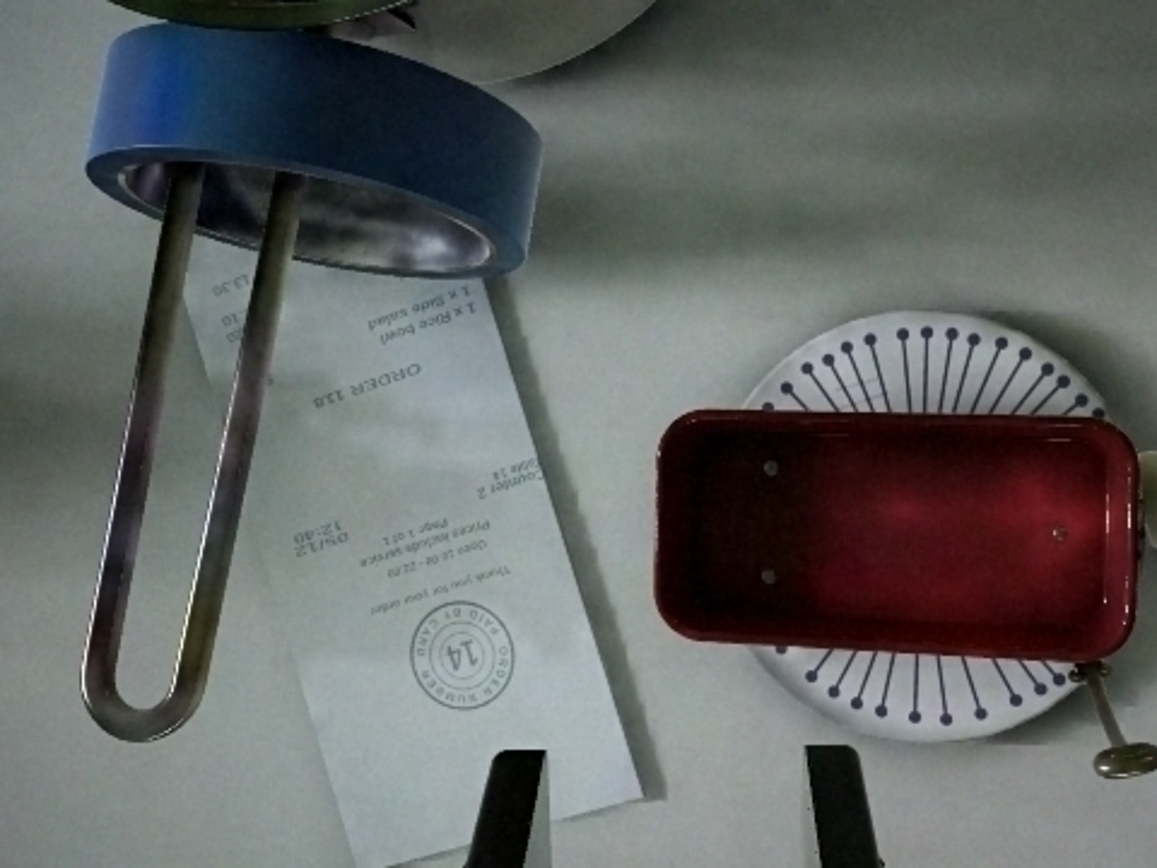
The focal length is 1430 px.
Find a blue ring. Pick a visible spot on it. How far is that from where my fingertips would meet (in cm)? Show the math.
Where the fingertips would meet: at (677, 811), depth: about 18.0 cm
Blue ring: at (369, 128), depth: about 26.6 cm
Ahead = object depth - fingertip depth = 26.6 - 18.0 = 8.6 cm
Right of the fingertips: about -5.9 cm
Down from the fingertips: about -10.4 cm
Straight-line distance = sqrt(ahead^2 + right^2 + down^2) = sqrt(8.6^2 + (-5.9)^2 + (-10.4)^2) = 14.7 cm
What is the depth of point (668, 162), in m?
0.356
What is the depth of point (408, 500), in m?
0.369
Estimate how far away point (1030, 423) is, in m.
0.289
